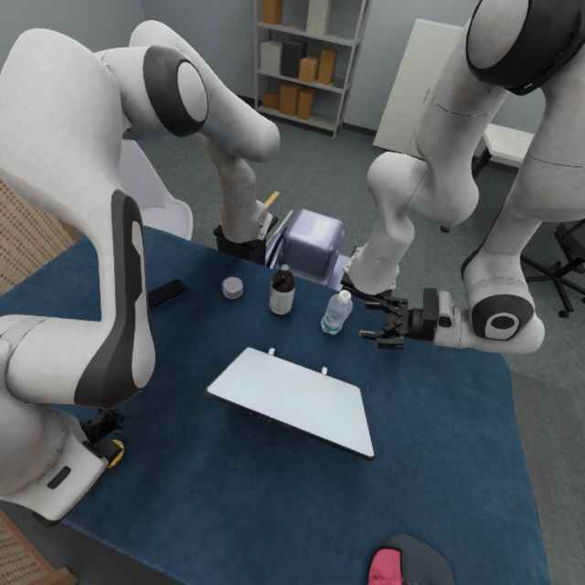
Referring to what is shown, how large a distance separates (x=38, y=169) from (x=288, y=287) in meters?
0.458

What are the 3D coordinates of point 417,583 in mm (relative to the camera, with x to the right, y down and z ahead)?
(219, 510, 425)

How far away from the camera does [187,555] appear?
0.417m

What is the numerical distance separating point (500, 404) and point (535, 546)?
0.887 ft

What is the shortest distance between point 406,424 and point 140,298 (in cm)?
62.5

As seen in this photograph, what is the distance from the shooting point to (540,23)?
0.743ft

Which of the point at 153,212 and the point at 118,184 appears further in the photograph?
the point at 153,212

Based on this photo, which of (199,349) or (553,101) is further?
(199,349)

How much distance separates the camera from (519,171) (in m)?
0.327

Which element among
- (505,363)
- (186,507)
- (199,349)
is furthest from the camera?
(505,363)

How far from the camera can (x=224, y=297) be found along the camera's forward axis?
74.5cm

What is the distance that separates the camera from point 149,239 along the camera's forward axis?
0.855 meters

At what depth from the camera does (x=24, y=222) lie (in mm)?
928

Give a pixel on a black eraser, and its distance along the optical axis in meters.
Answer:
(169, 296), 0.697 meters

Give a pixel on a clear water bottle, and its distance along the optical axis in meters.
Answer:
(330, 322), 0.652 meters

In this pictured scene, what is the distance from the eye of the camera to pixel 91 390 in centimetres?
25.3

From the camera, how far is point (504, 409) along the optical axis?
63.2cm

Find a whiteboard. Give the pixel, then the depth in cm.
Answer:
(319,404), 47.1 cm

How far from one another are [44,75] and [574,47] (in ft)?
1.691

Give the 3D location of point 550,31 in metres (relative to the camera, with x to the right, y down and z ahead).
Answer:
(0.242, -0.244, 0.227)
